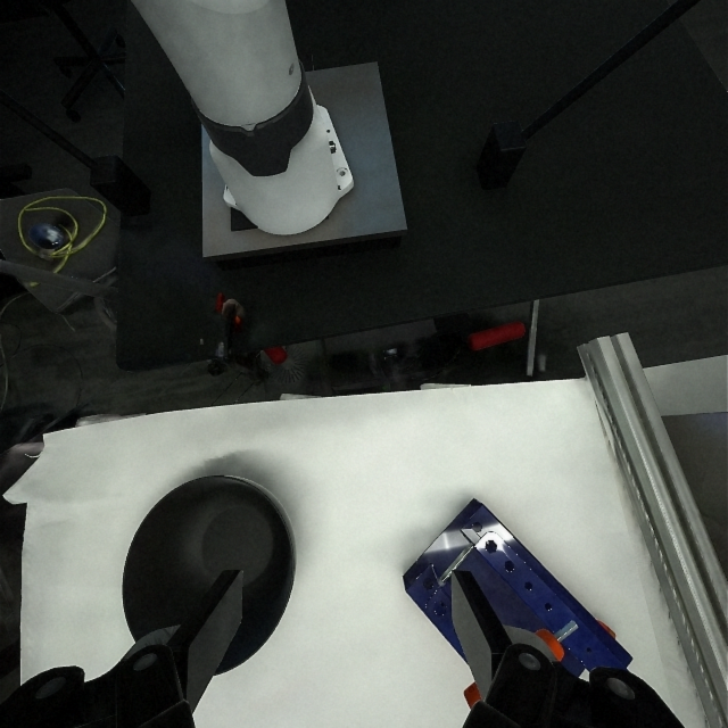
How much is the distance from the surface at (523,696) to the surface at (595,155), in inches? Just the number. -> 27
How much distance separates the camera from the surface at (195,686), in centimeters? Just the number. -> 9
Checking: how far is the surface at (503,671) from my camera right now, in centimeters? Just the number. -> 7
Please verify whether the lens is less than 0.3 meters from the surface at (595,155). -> no
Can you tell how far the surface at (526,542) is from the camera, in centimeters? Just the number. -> 34
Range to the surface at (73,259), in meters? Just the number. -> 0.78
